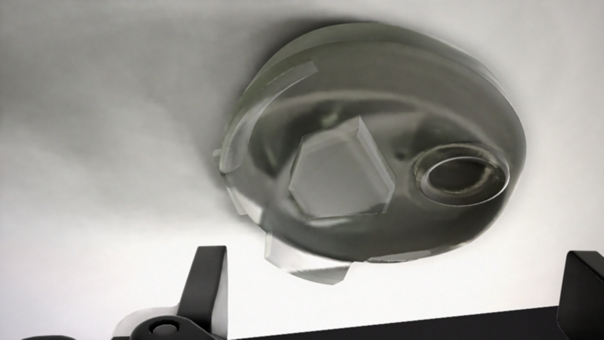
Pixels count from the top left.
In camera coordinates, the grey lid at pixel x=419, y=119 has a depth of 6.8in.
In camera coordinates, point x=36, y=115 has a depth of 7.9in.
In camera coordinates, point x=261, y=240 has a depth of 8.8in.
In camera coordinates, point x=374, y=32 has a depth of 6.4in.
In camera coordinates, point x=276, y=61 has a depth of 6.5in.
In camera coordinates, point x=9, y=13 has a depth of 7.0in.
